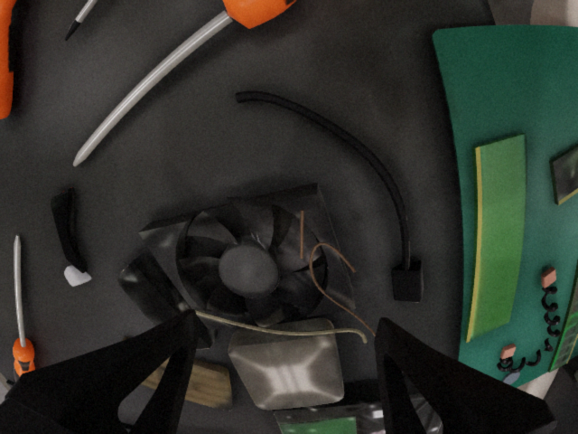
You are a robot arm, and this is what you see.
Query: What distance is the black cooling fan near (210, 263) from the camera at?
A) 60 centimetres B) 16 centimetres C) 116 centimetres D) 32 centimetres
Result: B)
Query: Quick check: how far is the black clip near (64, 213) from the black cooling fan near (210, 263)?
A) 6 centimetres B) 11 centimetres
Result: B)
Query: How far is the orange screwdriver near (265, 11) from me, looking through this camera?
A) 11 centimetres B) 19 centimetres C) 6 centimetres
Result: A)
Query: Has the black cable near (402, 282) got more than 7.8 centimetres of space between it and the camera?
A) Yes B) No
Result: A)
